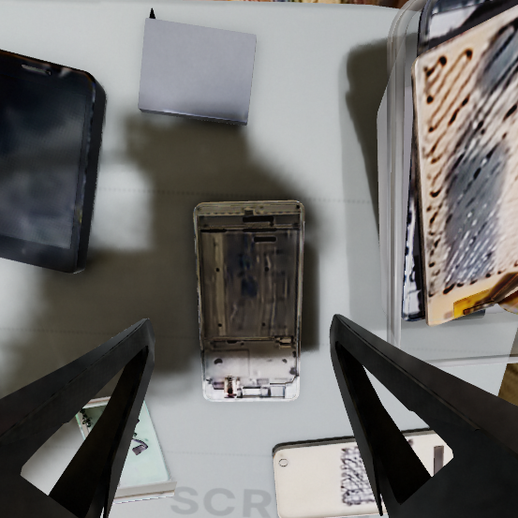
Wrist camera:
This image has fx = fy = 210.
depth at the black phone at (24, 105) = 108 mm.
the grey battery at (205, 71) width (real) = 59 mm.
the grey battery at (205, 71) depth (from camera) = 111 mm.
